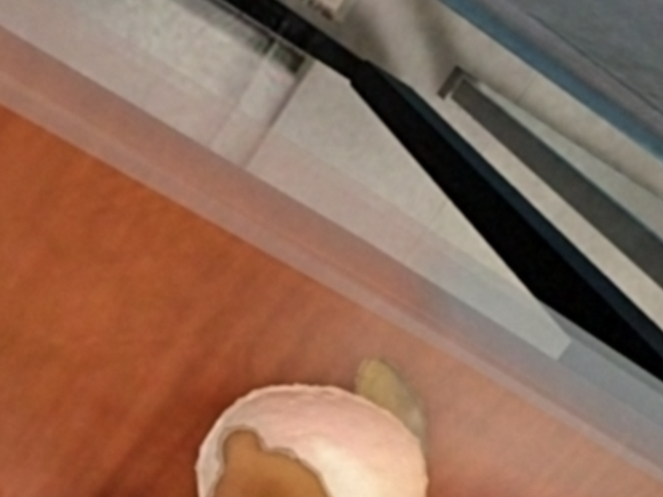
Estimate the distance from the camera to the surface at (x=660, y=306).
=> approximately 42.4 inches
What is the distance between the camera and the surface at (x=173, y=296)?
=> approximately 7.2 inches
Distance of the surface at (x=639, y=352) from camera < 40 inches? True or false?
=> true
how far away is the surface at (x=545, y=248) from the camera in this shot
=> approximately 22.0 inches
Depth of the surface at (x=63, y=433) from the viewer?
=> approximately 7.4 inches
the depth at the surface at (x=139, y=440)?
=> approximately 7.6 inches
